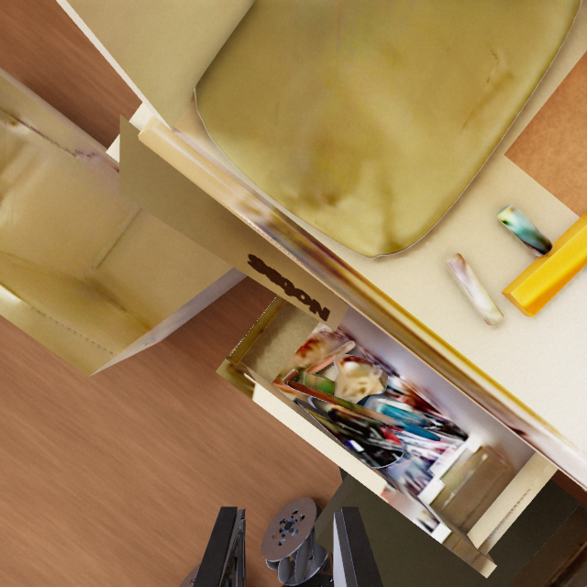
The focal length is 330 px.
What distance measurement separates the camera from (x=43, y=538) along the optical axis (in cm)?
97.3

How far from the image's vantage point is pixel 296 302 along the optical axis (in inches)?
11.07

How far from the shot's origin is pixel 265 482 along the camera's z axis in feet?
3.177

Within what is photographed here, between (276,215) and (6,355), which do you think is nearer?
(276,215)

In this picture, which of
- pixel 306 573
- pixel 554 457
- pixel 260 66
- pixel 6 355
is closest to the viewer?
pixel 260 66

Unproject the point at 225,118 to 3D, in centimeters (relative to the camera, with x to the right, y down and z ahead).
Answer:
(-3.8, -9.7, 18.5)

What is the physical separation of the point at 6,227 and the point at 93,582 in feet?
3.452

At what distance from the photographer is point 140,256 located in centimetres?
59.4

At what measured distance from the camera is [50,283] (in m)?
0.596

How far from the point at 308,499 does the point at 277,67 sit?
101.1 centimetres

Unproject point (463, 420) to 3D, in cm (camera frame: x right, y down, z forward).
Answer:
(19.8, 14.8, 38.5)

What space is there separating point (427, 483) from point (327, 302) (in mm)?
273

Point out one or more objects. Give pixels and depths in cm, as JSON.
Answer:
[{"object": "small rounded bar", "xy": [508, 219], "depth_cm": 18.9}, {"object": "yellow block", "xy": [546, 273], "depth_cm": 18.9}]

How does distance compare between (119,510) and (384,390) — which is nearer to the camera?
(384,390)

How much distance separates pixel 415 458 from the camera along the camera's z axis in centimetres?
38.7

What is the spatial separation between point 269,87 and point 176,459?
1.036 m

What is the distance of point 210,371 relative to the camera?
3.118ft

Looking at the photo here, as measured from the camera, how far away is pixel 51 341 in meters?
0.602
